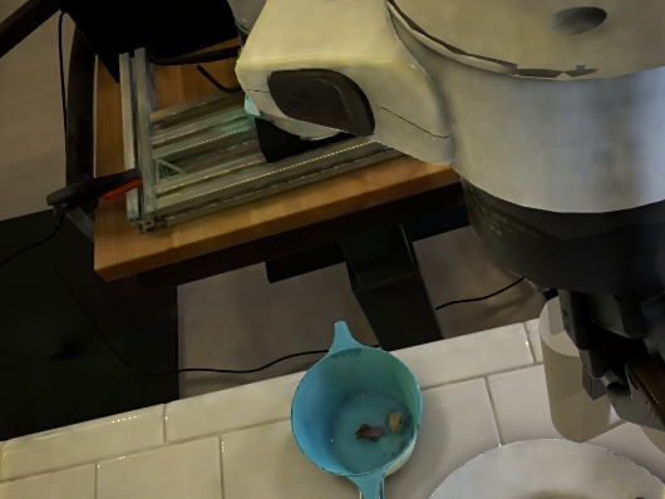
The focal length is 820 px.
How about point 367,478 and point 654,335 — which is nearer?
point 654,335

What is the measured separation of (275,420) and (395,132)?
19.95 inches

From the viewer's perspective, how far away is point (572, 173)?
17.7cm

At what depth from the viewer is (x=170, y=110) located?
3.299ft

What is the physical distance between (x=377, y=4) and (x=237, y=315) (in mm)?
1675

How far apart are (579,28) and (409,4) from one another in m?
0.036

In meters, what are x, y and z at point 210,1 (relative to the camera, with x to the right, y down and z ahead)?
(-0.156, -0.315, 1.036)

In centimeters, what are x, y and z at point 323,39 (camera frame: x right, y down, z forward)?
(-0.2, -5.1, 19.9)

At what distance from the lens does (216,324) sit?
1845 millimetres

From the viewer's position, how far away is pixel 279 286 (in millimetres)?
1853

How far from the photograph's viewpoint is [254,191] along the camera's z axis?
0.939 metres

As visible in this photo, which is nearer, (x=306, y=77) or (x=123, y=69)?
(x=306, y=77)

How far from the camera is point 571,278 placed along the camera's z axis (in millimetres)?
232

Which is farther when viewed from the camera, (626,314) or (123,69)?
(123,69)

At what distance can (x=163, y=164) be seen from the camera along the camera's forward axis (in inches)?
38.19

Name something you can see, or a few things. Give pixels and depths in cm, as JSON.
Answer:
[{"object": "teal cup", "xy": [355, 388], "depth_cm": 65.5}]

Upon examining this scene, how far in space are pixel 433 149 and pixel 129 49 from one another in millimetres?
958

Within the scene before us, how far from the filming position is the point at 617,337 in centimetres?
29.5
